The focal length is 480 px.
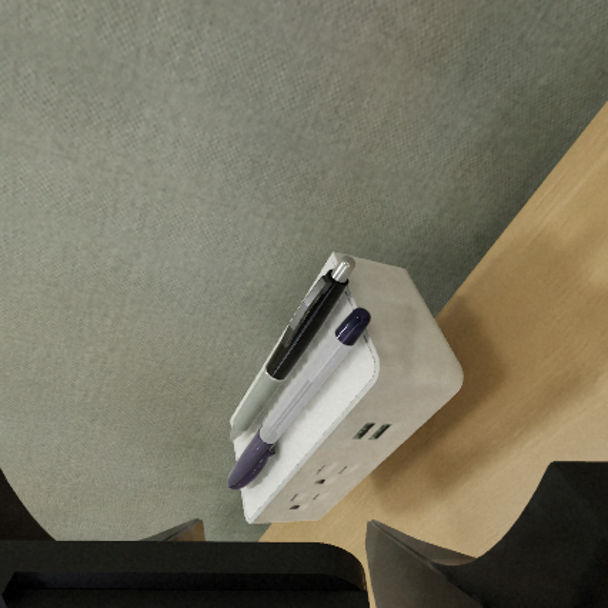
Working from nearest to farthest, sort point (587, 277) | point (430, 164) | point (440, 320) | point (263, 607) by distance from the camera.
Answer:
point (263, 607) → point (587, 277) → point (440, 320) → point (430, 164)

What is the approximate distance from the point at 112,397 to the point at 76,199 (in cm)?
18.7

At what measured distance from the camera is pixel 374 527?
0.449 feet

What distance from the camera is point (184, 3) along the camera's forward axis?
9.08 inches

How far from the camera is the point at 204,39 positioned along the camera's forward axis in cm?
24.2

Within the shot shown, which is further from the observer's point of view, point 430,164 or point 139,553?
point 430,164

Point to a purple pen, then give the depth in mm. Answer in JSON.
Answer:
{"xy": [256, 464], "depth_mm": 239}

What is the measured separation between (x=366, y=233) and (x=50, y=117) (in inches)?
8.01

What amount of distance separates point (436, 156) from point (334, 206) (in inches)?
2.78

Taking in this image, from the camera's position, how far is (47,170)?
267 mm

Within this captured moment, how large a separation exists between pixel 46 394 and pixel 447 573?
0.382 m

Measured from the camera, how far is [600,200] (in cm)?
19.8

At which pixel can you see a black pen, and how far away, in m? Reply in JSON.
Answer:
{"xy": [299, 337], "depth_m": 0.211}

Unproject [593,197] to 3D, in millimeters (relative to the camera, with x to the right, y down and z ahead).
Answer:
(118, -43, 201)

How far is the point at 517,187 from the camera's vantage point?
1.111 feet

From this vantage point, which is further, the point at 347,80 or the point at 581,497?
the point at 347,80

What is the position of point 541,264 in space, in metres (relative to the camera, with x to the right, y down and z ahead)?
(0.105, -0.017, 0.216)

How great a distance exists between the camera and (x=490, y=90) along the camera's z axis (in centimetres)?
28.9

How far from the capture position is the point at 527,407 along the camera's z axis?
0.209 metres
